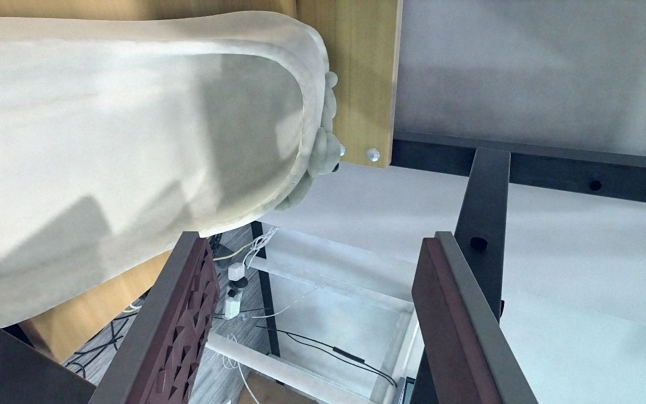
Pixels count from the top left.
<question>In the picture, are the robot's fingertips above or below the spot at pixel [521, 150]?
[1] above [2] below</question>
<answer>2</answer>
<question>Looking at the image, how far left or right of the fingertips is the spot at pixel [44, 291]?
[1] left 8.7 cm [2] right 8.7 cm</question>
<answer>1</answer>
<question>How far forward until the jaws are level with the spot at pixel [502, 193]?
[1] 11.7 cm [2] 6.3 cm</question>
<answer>1</answer>
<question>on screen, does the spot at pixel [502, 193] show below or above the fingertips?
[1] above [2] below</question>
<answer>1</answer>
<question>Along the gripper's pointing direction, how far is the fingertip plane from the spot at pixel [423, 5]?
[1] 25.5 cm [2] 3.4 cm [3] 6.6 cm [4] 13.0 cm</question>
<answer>1</answer>
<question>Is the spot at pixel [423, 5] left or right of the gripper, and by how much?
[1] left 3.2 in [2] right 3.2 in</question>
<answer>2</answer>
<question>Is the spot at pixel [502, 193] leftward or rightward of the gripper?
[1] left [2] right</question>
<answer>2</answer>
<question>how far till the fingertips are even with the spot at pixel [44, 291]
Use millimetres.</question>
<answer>14 mm</answer>
